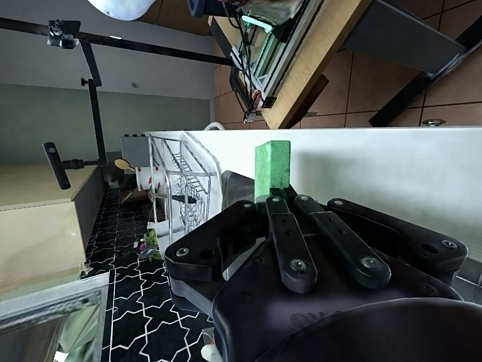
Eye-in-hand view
Q: Where's the metal dish rack seen at column 186, row 174 relative to the claw, left or right?
A: Left, judging by the image.
Q: If I'm looking through this camera, how far away is the metal dish rack seen at column 186, row 174?
A: It's about 47.9 cm away.
